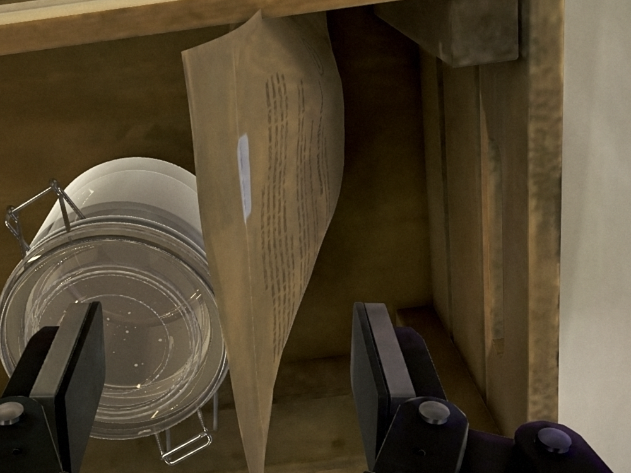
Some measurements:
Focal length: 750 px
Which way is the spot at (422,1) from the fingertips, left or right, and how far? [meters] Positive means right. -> 0.064
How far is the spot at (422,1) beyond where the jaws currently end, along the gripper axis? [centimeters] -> 10.4
